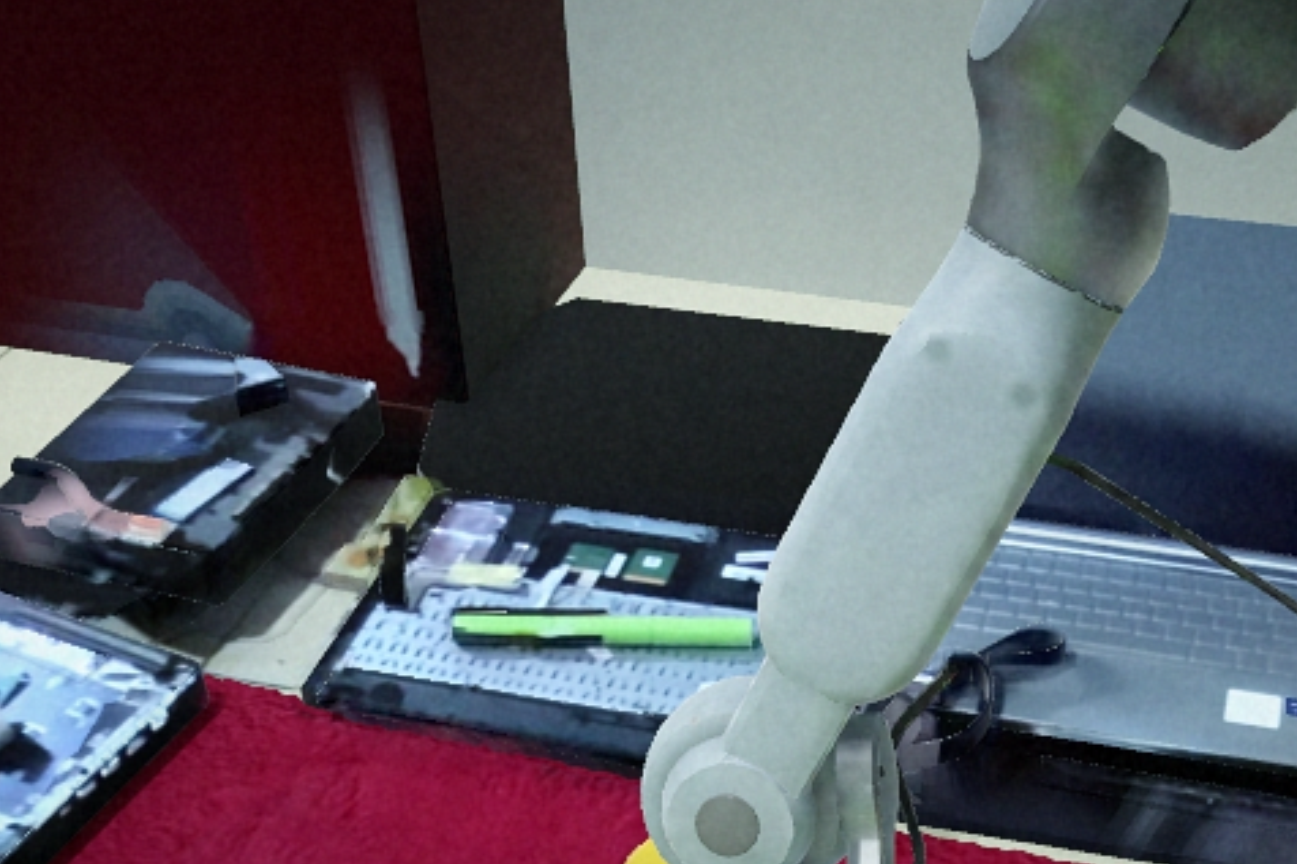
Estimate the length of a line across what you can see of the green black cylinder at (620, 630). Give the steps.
Actual size ≈ 19.4 cm
Edge pixels: (452, 628), (751, 632)
Apparent size = sqrt((751 - 452)^2 + (632 - 628)^2) = 299 px
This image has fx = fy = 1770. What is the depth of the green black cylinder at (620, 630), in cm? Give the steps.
Depth = focal length * actual size / apparent size = 1770 * 19.4 / 299 = 114.8 cm
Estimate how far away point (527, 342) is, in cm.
148.9
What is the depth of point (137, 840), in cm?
103.1
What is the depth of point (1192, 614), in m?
1.136
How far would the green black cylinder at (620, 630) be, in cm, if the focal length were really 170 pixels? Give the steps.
Depth = focal length * actual size / apparent size = 170 * 19.4 / 299 = 11.0 cm
